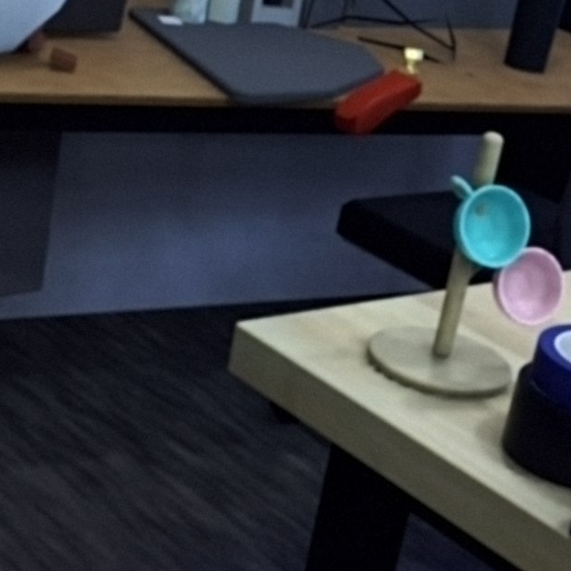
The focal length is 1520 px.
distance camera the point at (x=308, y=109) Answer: around 2.50 m
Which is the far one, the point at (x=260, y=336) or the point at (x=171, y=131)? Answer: the point at (x=171, y=131)
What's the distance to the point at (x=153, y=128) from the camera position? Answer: around 2.36 m
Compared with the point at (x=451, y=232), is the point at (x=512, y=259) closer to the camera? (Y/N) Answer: Y
